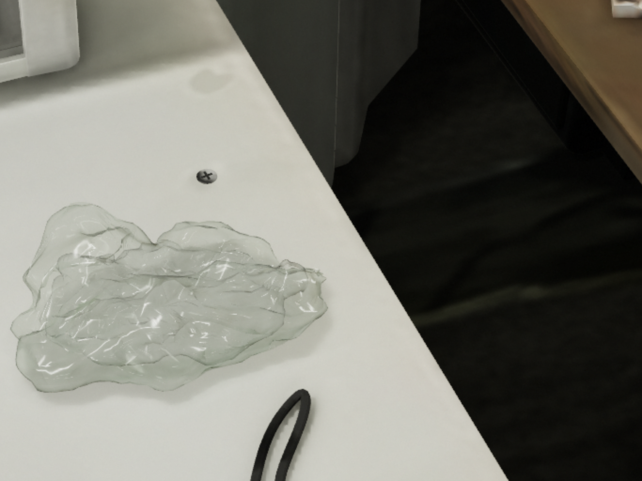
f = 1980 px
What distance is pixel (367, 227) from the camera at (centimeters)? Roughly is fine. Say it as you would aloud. One hundred seventy-eight centimetres
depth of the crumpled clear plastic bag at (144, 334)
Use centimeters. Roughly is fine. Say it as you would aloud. Sixty centimetres
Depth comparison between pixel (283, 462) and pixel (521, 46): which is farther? Pixel (521, 46)
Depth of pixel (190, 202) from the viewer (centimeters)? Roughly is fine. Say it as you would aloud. Sixty-seven centimetres
